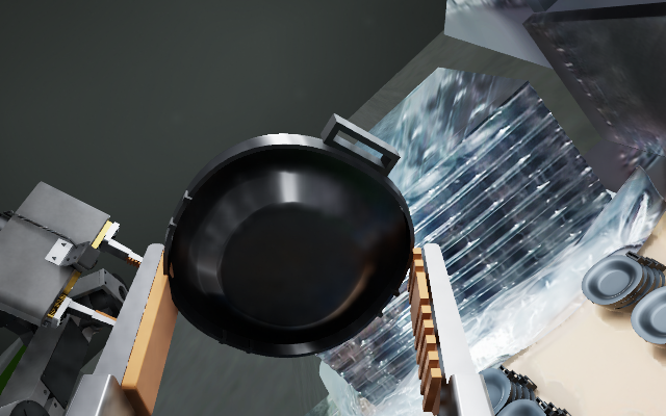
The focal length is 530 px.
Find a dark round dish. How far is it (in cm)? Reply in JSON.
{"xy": [245, 229], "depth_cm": 12.2}
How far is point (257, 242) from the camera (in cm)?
12.5
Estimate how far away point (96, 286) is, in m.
0.713
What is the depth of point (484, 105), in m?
0.605
